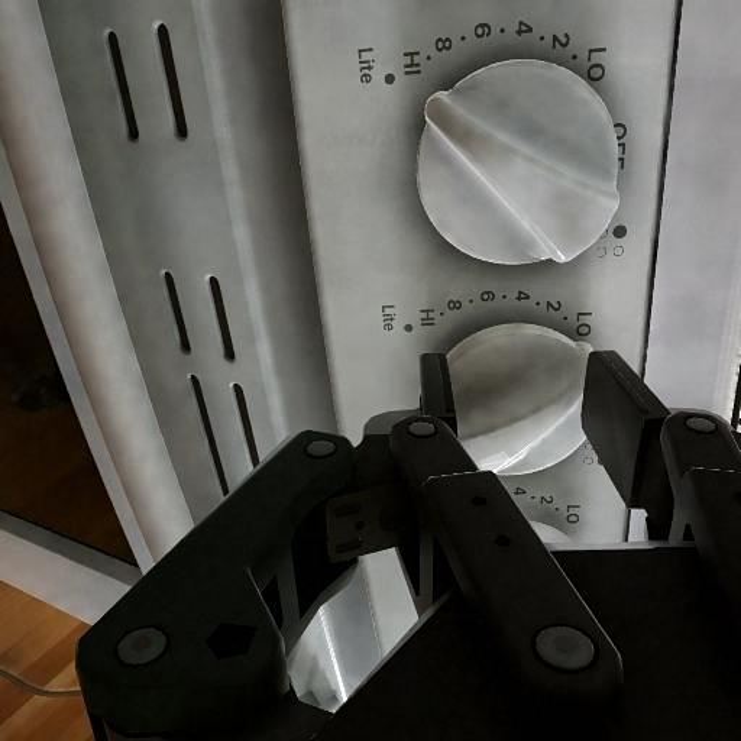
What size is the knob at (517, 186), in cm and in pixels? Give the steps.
Actual size: about 5.0 cm
Endpoints: (514, 59), (520, 263)
Apparent size = sqrt((520 - 514)^2 + (263 - 59)^2) = 204 px
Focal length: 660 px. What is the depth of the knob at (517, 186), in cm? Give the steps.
Distance = focal length * actual size / apparent size = 660 * 5.0 / 204 = 16.2 cm
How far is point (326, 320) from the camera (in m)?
0.207
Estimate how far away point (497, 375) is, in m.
0.194
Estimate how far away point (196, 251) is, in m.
0.231
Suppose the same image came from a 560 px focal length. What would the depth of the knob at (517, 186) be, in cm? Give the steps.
Distance = focal length * actual size / apparent size = 560 * 5.0 / 204 = 13.7 cm
